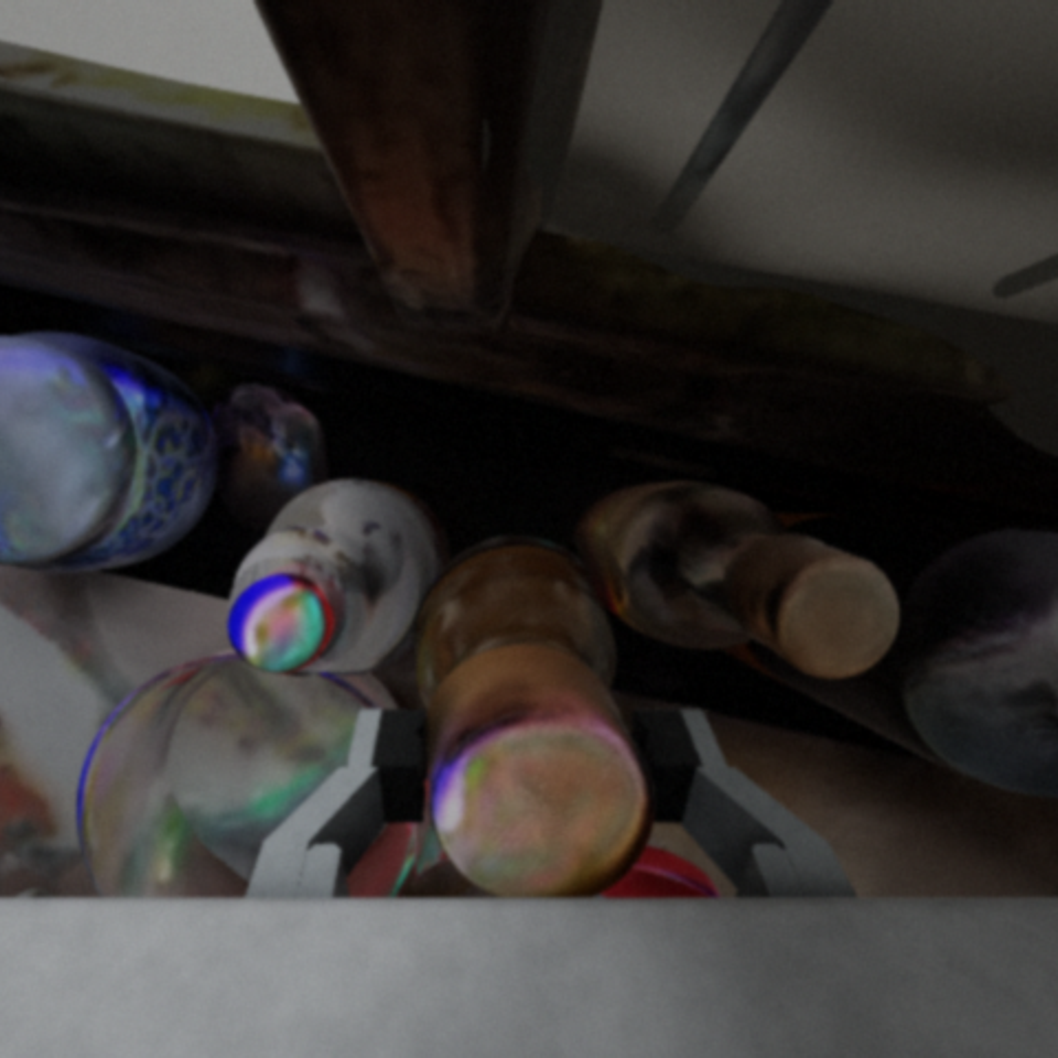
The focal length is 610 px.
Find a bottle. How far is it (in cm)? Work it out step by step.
Pixel: (646, 556)
Edges: (645, 634), (698, 482)
Span in the image = sqrt((698 - 645)^2 + (634 - 482)^2) = 161 px
Actual span ≈ 6.7 cm
Depth = focal length * actual span / span in the image = 610 * 6.7 / 161 = 25.4 cm
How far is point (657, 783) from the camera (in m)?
0.123
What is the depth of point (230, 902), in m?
0.089
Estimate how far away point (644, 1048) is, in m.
0.073
